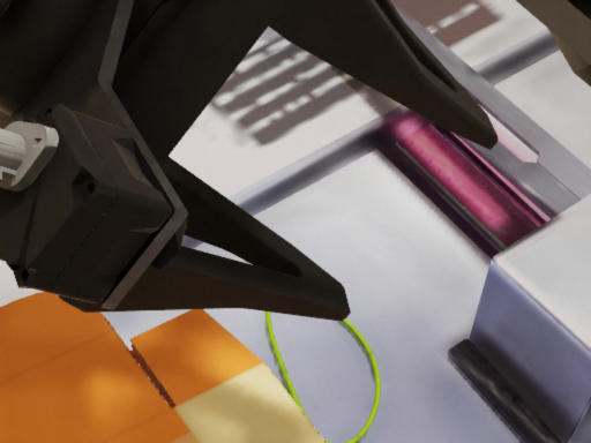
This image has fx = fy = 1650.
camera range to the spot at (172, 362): 47.1 centimetres.
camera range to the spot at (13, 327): 47.2 centimetres.
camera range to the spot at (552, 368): 51.6 centimetres.
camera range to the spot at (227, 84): 58.8 centimetres.
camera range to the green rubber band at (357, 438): 51.7 centimetres.
